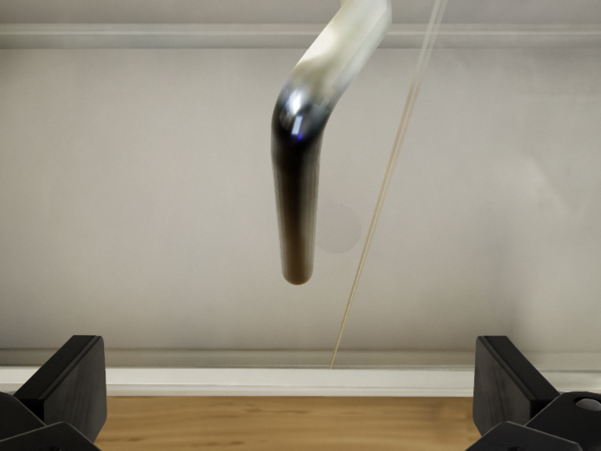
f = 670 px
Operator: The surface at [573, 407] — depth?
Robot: 0.1 metres
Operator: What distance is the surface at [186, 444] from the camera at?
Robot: 1.2 metres
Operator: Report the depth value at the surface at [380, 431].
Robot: 1.2 metres
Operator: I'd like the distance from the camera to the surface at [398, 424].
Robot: 1.2 metres
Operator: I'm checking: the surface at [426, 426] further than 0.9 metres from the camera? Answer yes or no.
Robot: Yes
